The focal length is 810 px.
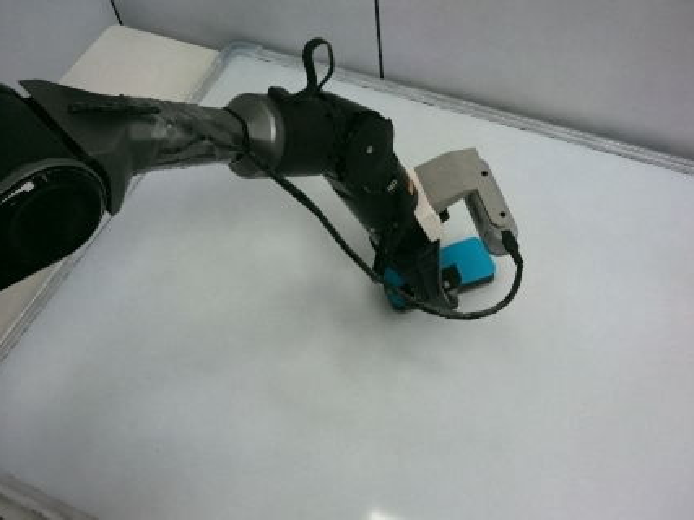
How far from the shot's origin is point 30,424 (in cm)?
77.1

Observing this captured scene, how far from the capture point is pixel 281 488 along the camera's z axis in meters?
0.71

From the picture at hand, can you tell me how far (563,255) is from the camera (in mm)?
817

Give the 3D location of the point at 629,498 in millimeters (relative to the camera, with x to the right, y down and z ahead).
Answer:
(236, 199, 676)

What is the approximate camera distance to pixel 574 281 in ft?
2.62

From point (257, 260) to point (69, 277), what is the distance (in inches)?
7.93

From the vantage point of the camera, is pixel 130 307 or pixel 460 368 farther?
pixel 130 307

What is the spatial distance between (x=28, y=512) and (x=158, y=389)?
0.506 ft

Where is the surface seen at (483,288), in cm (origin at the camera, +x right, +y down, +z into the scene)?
(13.6, 2.8, 80.5)

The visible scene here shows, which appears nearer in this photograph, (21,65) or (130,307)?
(130,307)

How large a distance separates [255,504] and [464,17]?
534 mm

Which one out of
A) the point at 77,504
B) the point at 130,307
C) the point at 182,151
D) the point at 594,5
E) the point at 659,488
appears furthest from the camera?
the point at 130,307

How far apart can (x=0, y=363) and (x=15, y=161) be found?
479mm

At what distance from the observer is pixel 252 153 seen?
0.52 metres

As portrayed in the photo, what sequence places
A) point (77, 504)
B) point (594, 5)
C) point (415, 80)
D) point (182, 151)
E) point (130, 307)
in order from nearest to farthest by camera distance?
point (182, 151) < point (77, 504) < point (594, 5) < point (130, 307) < point (415, 80)

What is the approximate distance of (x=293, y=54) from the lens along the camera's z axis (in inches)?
40.28

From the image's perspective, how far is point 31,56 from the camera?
1.00 metres

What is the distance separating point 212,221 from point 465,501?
1.316ft

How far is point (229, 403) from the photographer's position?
76.2cm

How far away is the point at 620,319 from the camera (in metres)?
0.77

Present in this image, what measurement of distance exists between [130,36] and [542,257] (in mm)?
630

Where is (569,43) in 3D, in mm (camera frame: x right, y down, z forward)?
(228, -222, 829)

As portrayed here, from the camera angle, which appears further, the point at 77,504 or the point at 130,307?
the point at 130,307
